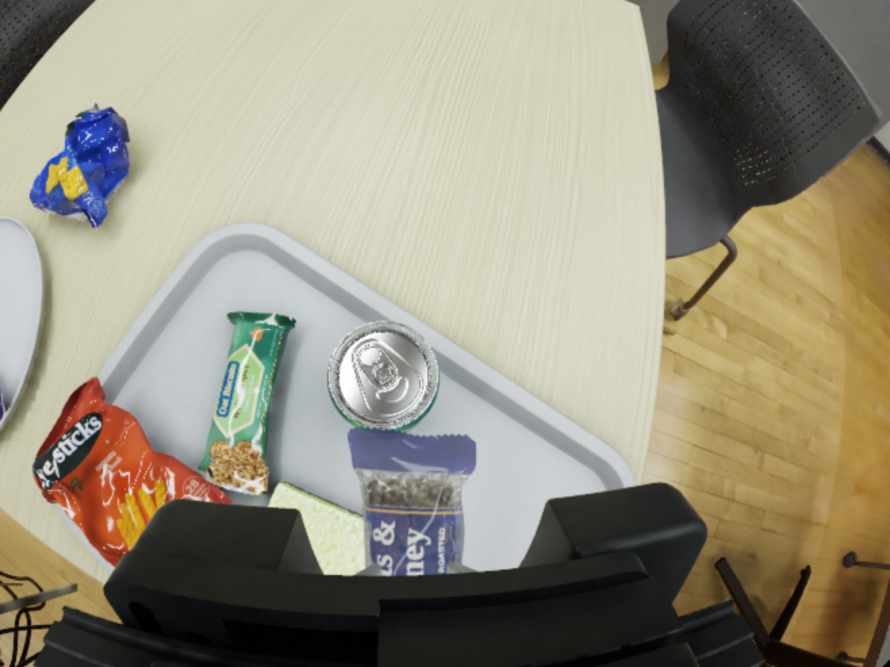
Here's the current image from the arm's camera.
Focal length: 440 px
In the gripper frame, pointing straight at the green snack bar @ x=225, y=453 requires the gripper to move down.
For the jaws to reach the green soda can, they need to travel 0.1 cm to the left, 4.0 cm up and 8.8 cm forward.
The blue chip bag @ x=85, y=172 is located 40.6 cm from the end effector's fingertips.
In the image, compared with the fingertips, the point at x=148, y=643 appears lower.
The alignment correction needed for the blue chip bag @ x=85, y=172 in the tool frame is 29.1 cm to the left and 16.4 cm up.
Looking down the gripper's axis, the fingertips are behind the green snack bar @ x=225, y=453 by 12.7 cm.
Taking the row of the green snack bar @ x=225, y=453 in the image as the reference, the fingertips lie below it.
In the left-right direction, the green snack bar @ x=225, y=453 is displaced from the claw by 12.3 cm to the left.
